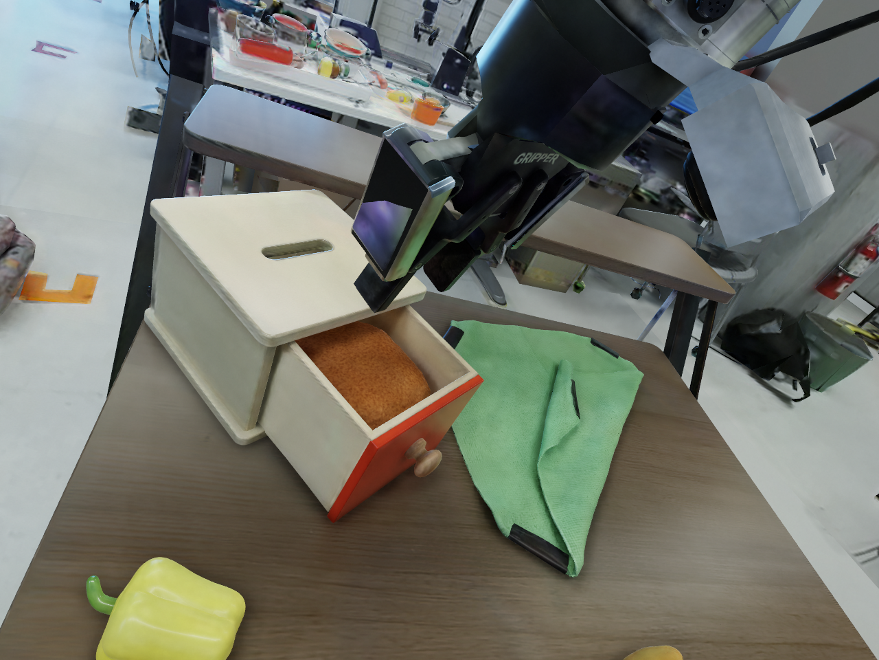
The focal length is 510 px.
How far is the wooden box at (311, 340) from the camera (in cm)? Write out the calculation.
True span ~ 24.8 cm
Endpoints: (204, 196), (407, 468)
Span in pixels = sqrt((407 - 204)**2 + (468 - 196)**2) = 339 px
Distance from the camera = focal length * true span / span in pixels = 510 * 24.8 / 339 = 37.3 cm
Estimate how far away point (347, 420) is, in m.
0.30
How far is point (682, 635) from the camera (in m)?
0.38
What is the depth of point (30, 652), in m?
0.24
